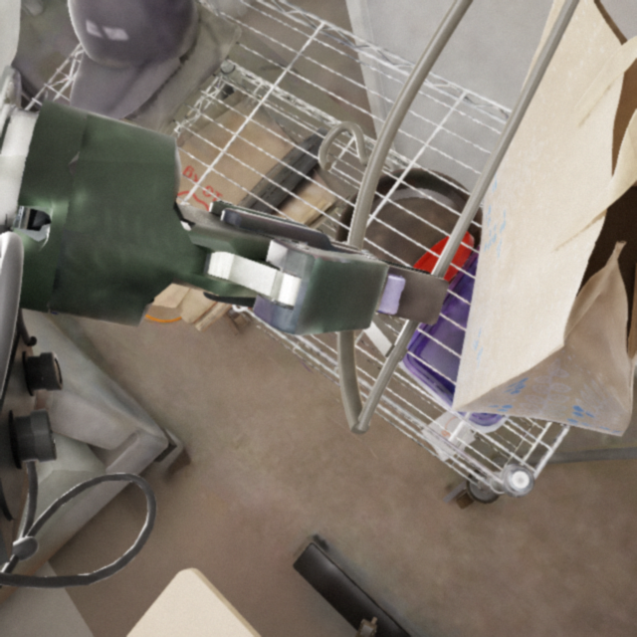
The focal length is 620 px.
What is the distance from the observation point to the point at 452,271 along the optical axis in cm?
93.1

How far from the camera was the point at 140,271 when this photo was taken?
204 mm

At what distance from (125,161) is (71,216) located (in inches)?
1.00

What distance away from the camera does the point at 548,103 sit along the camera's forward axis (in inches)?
20.79

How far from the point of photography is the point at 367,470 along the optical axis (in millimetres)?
1678

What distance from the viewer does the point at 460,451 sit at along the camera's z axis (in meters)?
0.694

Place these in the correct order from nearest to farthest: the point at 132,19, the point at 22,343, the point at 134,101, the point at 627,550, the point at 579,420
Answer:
the point at 22,343 → the point at 579,420 → the point at 132,19 → the point at 134,101 → the point at 627,550

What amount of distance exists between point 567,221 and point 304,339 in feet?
1.278

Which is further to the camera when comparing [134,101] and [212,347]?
[212,347]

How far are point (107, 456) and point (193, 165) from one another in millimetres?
823

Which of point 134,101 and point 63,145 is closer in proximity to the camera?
point 63,145

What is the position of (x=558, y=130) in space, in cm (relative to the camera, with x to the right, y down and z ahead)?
(20.0, -15.6, 51.2)

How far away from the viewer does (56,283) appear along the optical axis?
20.1cm

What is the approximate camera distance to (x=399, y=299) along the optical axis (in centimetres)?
27.0

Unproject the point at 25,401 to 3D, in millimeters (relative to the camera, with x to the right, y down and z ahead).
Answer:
(-118, 33, 247)

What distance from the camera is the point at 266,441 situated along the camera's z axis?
1.762 meters

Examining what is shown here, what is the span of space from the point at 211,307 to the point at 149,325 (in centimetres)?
89.5

